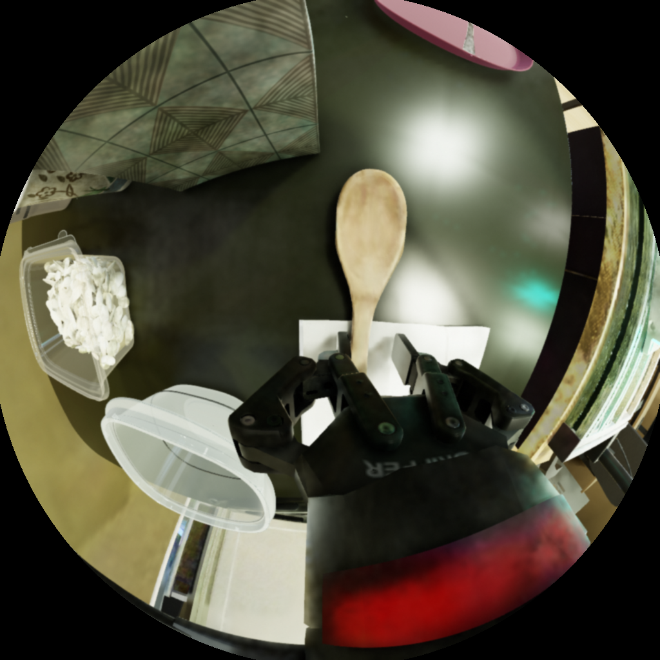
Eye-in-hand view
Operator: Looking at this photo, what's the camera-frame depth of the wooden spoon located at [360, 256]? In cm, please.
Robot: 14.6 centimetres
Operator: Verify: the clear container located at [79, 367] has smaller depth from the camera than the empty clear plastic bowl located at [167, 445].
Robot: Yes
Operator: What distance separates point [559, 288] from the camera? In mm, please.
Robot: 162 millimetres
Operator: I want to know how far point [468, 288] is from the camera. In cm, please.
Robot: 16.5 centimetres
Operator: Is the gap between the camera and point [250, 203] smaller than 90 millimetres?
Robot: No
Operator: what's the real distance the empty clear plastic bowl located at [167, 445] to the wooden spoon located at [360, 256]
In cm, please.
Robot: 27.8 centimetres
